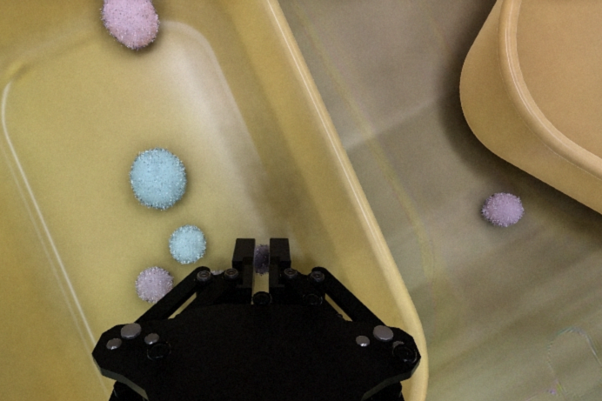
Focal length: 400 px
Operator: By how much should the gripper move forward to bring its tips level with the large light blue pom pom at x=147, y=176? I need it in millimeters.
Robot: 18 millimeters
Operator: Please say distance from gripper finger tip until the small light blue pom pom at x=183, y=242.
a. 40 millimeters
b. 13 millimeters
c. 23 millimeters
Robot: a
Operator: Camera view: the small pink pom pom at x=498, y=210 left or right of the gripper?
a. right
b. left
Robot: a
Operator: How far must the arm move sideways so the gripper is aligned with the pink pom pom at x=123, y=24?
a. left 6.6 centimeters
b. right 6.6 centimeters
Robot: a
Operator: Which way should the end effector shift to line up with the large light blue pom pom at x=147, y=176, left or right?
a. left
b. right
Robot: a
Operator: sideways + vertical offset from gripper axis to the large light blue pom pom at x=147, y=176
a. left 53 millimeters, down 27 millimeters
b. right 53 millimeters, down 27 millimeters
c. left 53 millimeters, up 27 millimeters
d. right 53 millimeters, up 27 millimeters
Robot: c
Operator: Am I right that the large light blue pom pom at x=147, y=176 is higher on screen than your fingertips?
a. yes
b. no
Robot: a
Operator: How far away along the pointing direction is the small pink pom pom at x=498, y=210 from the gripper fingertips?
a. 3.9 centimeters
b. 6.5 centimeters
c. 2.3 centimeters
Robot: c
